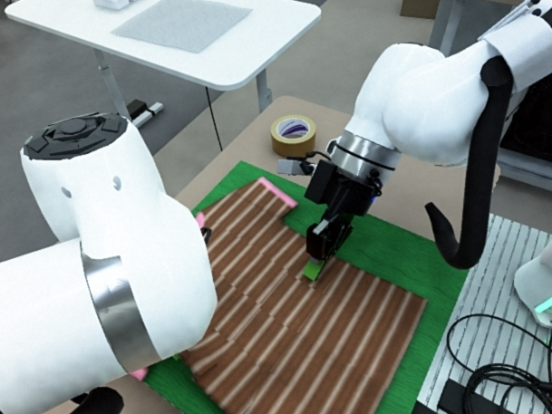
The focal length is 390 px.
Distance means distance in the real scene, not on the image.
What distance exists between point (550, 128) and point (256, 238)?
1.65 m

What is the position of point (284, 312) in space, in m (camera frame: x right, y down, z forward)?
(0.012, 0.162, 0.583)

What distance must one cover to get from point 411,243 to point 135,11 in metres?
1.57

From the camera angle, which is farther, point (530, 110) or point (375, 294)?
point (530, 110)

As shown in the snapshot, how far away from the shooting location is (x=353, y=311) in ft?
1.91

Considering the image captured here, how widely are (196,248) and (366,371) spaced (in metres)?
0.38

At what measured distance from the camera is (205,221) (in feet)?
2.32

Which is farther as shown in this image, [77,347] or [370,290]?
[370,290]

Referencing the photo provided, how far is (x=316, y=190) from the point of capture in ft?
1.90

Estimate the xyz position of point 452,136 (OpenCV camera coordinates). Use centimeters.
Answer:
(17.3, -6.9, 39.0)

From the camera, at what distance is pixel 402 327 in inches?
22.10

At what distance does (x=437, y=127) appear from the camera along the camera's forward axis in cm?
38.7

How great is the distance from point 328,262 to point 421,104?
0.32 m

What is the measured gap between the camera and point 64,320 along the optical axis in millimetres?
202

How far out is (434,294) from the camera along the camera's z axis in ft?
1.96

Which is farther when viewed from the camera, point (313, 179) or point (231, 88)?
point (231, 88)

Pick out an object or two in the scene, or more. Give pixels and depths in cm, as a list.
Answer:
- board (384, 239): 66.9 cm
- white table (268, 41): 143.1 cm
- grey rectangular sheet (188, 15): 157.8 cm

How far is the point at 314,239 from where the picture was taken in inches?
21.59
